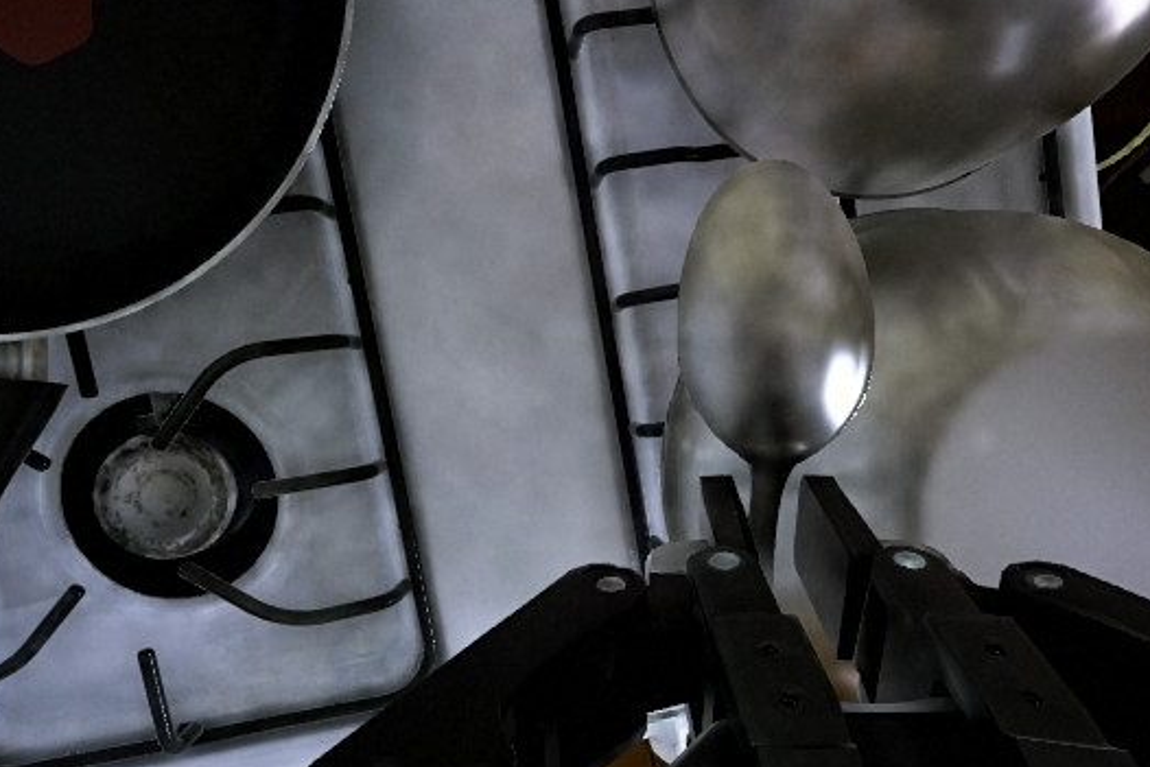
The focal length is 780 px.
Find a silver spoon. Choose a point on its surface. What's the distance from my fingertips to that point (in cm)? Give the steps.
Where the fingertips would meet: at (761, 521), depth ≈ 17.0 cm
Silver spoon: at (746, 304), depth ≈ 15.1 cm
Forward = object depth - fingertip depth = 15.1 - 17.0 = -1.9 cm
Right of the fingertips ≈ -0.6 cm
Down from the fingertips ≈ -4.4 cm
Straight-line distance = sqrt(forward^2 + right^2 + down^2) = sqrt((-1.9)^2 + (-0.6)^2 + (-4.4)^2) = 4.8 cm
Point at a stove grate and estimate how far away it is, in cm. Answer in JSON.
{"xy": [195, 728], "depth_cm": 35.8}
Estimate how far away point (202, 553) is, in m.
0.435
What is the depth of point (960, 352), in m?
0.211
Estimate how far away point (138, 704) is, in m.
0.382
